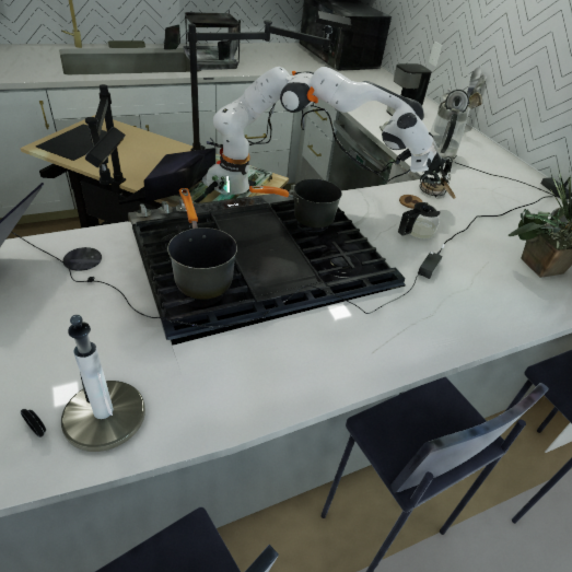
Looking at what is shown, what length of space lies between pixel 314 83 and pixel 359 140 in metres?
0.947

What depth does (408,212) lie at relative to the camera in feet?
5.559

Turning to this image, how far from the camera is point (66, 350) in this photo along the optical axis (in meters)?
1.241

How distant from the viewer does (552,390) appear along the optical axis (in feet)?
5.250

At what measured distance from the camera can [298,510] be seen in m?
1.887

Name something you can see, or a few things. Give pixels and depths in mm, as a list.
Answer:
- potted plant [547, 236]: 1598 mm
- bar stool [458, 439]: 1099 mm
- griddle plate [253, 229]: 1670 mm
- stove grate [141, 235]: 1594 mm
- pot [205, 275]: 1302 mm

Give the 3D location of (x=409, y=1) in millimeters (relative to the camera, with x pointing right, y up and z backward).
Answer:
(761, 1749, -2904)

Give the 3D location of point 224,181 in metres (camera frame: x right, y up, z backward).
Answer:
(-0.273, 0.471, -2.141)

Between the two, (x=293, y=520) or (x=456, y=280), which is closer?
(x=456, y=280)

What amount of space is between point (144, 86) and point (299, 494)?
90.71 inches

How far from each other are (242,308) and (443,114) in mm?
1421

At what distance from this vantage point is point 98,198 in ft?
7.665

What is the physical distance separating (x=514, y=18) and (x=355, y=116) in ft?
2.846

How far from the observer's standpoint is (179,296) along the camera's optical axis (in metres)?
1.437

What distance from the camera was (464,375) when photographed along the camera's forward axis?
1.838m

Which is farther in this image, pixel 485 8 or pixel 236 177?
pixel 485 8

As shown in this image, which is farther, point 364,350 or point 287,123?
point 287,123

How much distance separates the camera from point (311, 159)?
318.3cm
